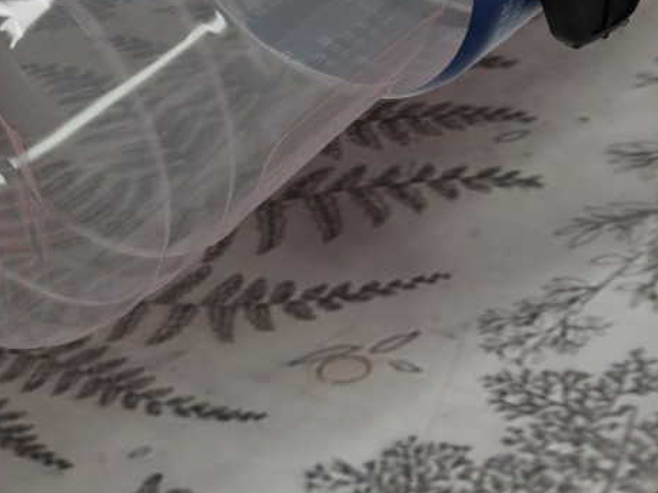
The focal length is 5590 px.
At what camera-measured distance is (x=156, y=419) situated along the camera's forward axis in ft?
2.59

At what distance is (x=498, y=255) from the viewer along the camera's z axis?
0.82m

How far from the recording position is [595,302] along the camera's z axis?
807 mm

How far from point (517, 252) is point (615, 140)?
34mm

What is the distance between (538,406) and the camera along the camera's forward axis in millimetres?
785

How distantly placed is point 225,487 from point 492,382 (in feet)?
0.14

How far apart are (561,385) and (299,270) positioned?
0.05 meters

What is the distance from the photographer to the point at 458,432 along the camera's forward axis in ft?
2.56

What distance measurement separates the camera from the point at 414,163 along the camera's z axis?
33.30 inches

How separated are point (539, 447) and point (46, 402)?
0.07 meters

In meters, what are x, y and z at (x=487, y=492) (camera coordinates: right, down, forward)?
(0.022, 0.034, 0.767)

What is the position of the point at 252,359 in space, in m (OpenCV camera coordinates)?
(-0.011, 0.016, 0.802)

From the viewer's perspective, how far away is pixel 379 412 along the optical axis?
787 millimetres

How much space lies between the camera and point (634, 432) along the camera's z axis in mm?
777

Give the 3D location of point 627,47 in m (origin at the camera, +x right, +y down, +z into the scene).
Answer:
(0.046, -0.031, 0.871)

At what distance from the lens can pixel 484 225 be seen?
828 millimetres
